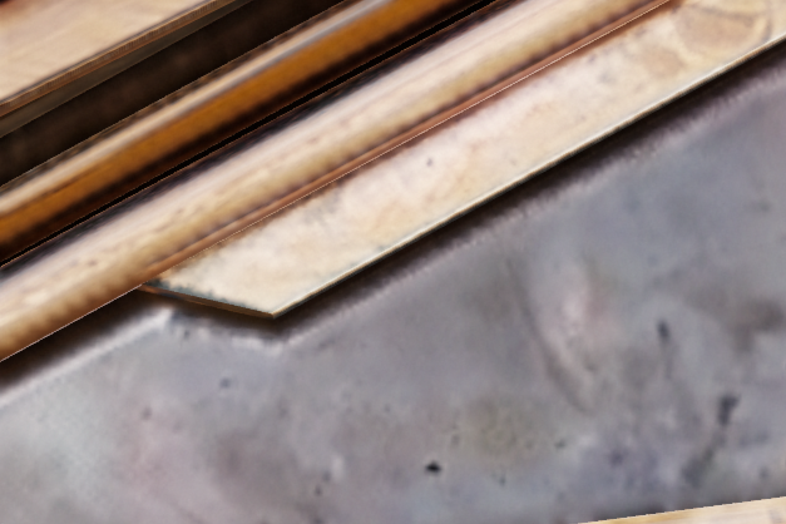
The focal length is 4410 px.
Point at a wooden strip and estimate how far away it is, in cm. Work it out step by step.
Location: (409, 187)
Opposite edges: (457, 114), (500, 195)
Apparent span = √((500 - 457)² + (195 - 114)²) = 92 px
Actual span ≈ 2.2 cm
Distance = focal length × actual span / apparent span = 4410 × 2.2 / 92 = 105.5 cm
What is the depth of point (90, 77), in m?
1.00
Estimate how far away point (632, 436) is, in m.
0.98
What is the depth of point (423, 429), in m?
0.98
